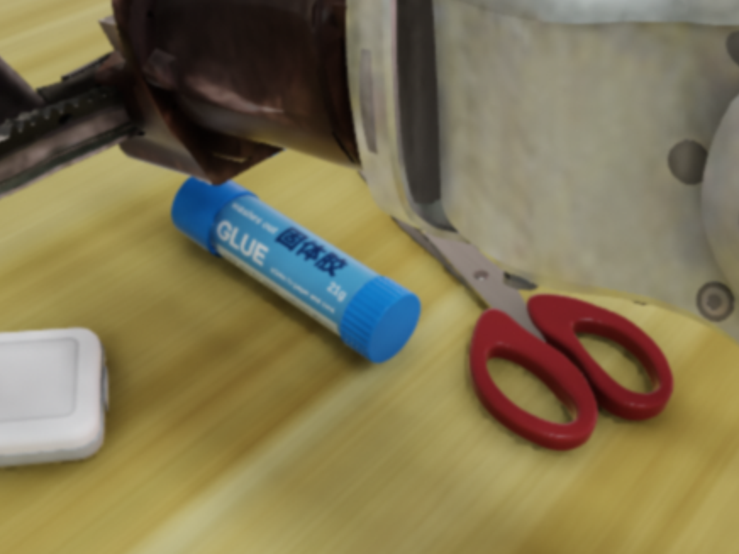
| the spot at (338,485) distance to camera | 0.281 metres |
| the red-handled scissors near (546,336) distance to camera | 0.329 metres |
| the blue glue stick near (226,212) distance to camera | 0.343 metres |
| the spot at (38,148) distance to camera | 0.188 metres |
